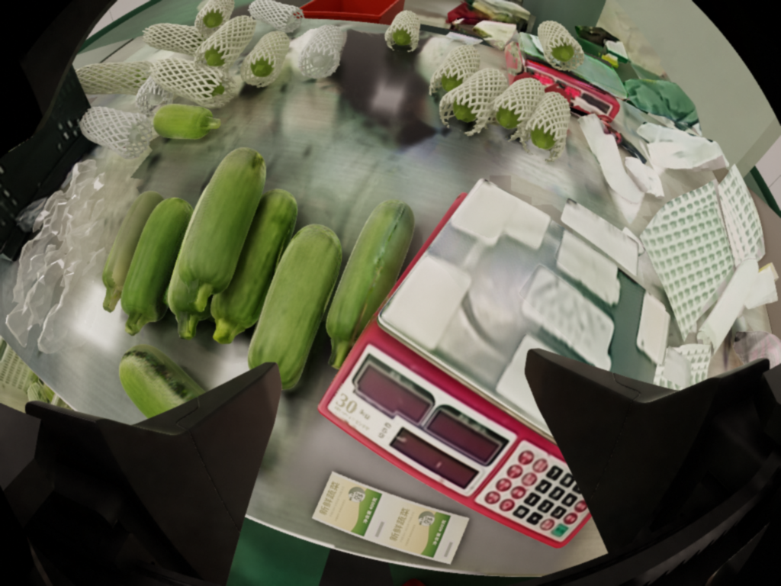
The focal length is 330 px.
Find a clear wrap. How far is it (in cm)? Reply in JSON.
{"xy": [81, 187], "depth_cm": 43.7}
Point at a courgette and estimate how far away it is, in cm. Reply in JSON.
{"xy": [295, 297], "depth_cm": 32.1}
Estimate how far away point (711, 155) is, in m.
0.51
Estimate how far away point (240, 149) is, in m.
0.36
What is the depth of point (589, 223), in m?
0.35
